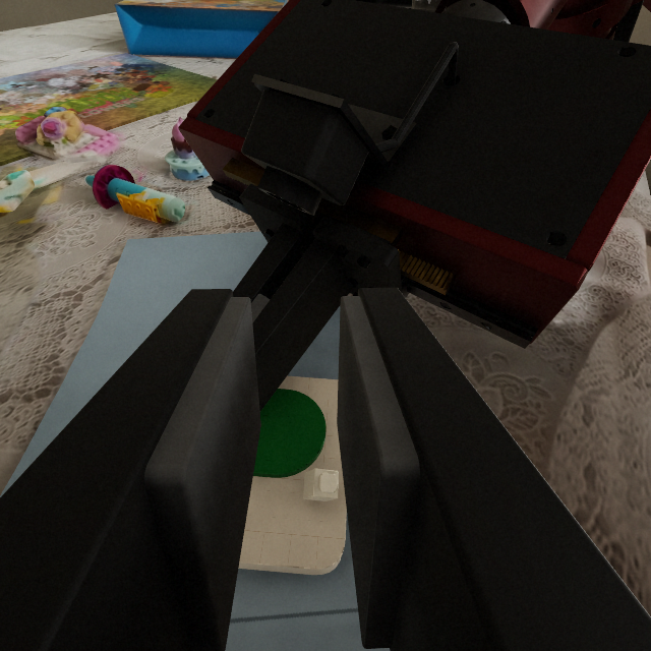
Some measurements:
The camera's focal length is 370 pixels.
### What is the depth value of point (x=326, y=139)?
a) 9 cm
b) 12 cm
a

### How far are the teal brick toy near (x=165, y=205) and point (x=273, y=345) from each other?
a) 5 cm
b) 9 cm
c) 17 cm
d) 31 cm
c

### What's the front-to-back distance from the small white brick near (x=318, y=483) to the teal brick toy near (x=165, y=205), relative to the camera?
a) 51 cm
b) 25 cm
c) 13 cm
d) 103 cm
c

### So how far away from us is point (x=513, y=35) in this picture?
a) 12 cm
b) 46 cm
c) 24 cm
a

